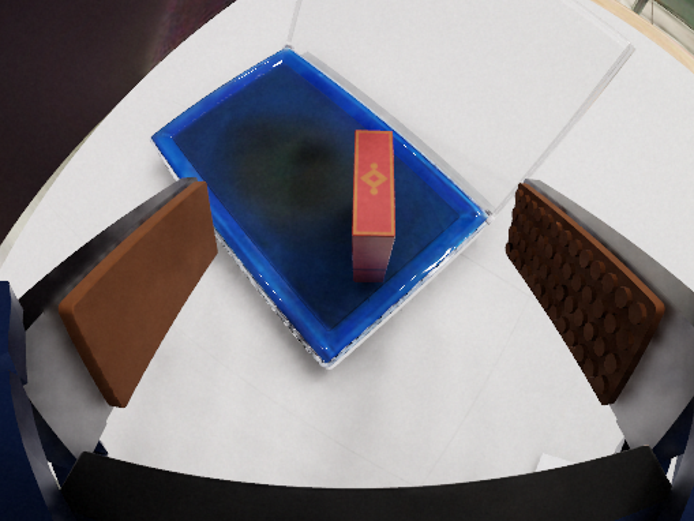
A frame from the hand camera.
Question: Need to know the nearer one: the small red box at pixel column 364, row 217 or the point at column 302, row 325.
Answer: The small red box at pixel column 364, row 217

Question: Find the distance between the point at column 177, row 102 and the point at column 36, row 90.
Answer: 93.0 centimeters

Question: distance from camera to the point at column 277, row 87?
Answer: 15.9 centimeters

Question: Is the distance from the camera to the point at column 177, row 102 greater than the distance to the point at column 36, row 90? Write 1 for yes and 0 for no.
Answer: 0

